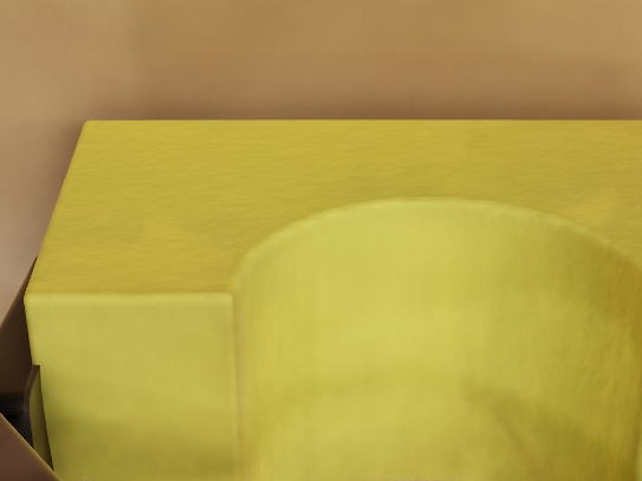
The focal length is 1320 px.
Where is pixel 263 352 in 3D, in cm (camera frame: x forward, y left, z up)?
(13.0, 0.6, -1.1)

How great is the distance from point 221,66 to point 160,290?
0.048 meters

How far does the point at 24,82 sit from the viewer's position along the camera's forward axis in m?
0.159

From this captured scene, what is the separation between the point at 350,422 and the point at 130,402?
0.102ft

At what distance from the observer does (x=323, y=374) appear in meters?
0.140

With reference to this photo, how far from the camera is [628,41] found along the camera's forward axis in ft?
0.517

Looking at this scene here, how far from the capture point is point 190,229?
0.417 ft

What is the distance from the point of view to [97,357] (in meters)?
0.120

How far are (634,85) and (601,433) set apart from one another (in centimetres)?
4.7

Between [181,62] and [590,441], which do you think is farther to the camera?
[181,62]

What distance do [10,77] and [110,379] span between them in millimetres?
53

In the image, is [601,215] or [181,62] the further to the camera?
[181,62]

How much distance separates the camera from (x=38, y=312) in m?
0.117

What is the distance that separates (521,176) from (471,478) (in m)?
0.036

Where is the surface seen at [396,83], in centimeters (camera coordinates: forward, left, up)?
(16.0, -0.9, 1.9)

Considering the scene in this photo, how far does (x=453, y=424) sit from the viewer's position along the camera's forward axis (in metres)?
0.147

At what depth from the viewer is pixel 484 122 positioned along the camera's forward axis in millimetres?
149

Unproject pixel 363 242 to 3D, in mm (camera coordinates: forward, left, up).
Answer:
(134, -4, 0)

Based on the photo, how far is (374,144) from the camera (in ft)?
0.472

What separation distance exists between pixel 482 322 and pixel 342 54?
3.9 cm

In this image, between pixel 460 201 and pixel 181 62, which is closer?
pixel 460 201
